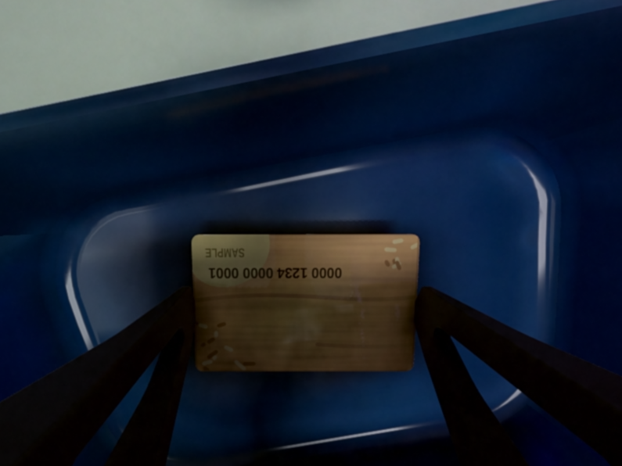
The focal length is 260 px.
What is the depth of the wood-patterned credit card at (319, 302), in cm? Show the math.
True size ~ 8.6 cm
Edge pixels: (195, 302), (414, 302)
Size in pixels = 414 - 195 = 219 px
Distance = focal length * true size / size in pixels = 260 * 8.6 / 219 = 10.2 cm
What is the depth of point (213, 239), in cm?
9.8
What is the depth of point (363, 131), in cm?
9.1
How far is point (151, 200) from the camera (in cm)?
11.4
